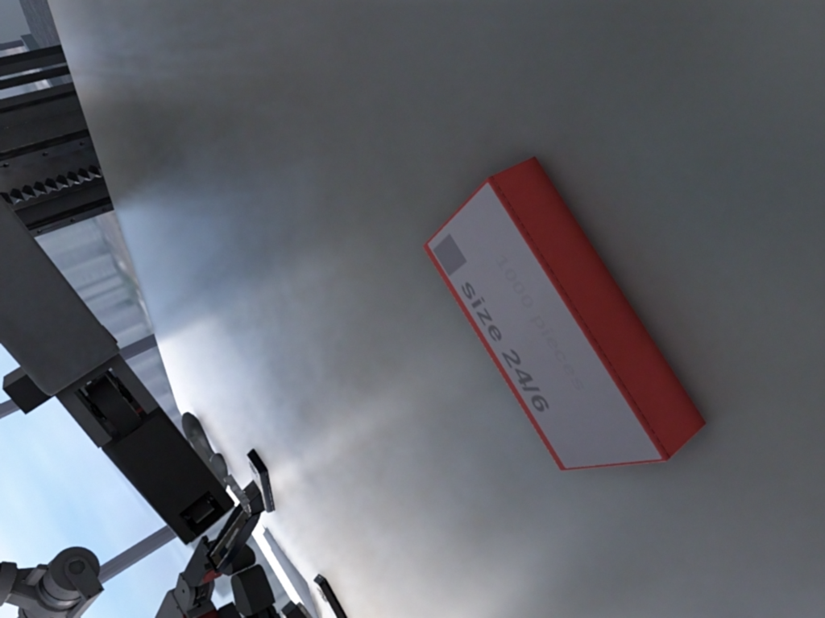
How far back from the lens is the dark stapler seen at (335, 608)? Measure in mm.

630 millimetres.

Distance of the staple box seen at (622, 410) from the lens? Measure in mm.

123 millimetres.

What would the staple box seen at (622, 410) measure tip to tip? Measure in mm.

69 millimetres.

